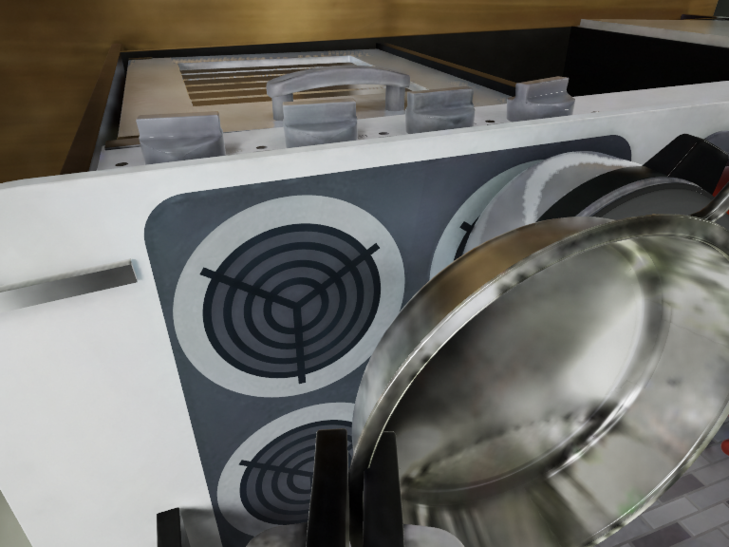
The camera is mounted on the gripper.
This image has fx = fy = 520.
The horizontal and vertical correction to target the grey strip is thirteen centimetres to the left and zero centimetres up.
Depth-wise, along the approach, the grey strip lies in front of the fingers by nine centimetres.
